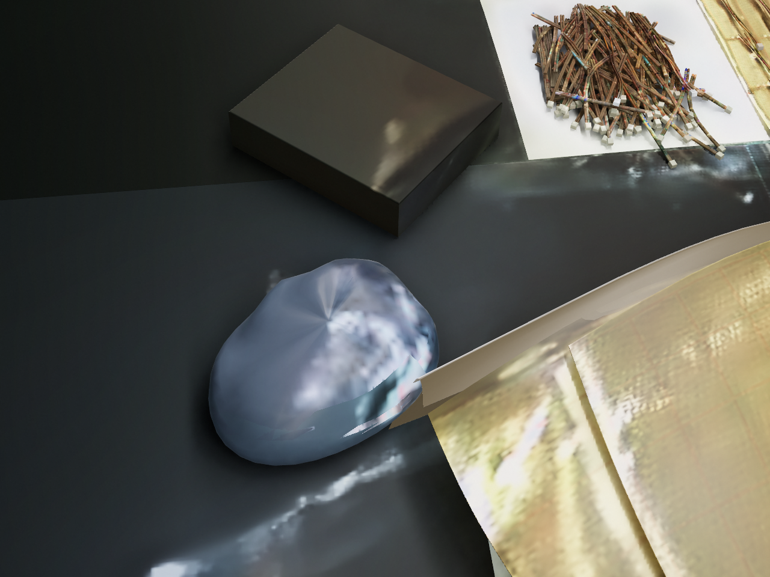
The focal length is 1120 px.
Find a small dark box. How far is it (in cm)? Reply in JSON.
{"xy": [403, 133], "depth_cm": 68.1}
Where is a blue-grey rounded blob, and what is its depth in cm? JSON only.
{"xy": [335, 321], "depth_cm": 57.2}
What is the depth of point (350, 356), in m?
0.560
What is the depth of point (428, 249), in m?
0.662
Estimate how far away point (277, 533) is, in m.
0.545
